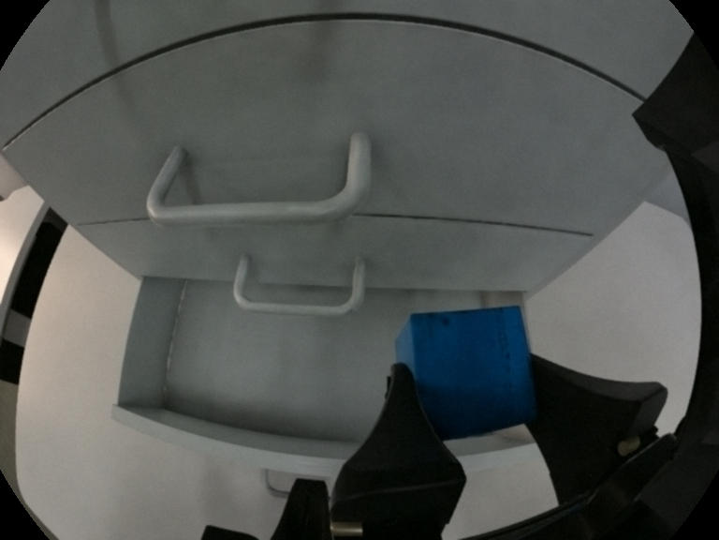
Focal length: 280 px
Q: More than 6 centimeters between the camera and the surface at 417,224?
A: yes
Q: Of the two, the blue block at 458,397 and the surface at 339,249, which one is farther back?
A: the surface at 339,249
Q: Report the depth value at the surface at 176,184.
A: about 9.4 centimeters
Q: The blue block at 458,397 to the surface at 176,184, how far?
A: about 13.4 centimeters
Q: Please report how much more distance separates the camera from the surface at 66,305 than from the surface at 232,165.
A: about 17.8 centimeters
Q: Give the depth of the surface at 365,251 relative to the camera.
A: about 14.0 centimeters
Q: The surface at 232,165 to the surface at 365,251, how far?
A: about 7.6 centimeters
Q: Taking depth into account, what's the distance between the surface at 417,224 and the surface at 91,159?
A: about 14.5 centimeters
